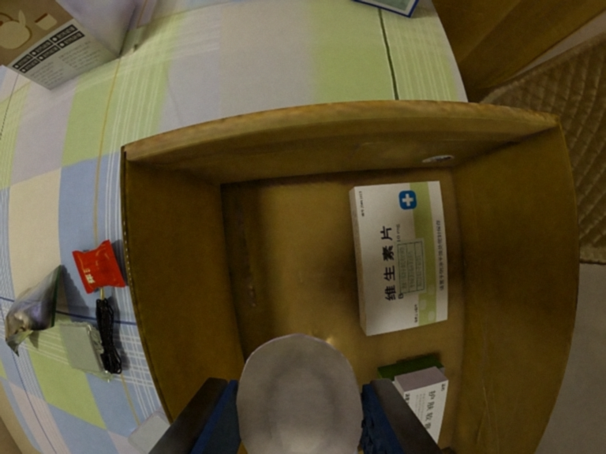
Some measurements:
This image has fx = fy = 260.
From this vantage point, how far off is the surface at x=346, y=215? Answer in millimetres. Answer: 210 mm
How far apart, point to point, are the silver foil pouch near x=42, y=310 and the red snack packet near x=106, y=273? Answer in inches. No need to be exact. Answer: 4 in
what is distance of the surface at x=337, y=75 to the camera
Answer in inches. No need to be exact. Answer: 8 in
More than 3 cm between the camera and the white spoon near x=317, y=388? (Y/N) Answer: Y
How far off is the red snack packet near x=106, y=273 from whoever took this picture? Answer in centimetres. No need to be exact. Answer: 20 cm
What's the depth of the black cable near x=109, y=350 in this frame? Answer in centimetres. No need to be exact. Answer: 20 cm
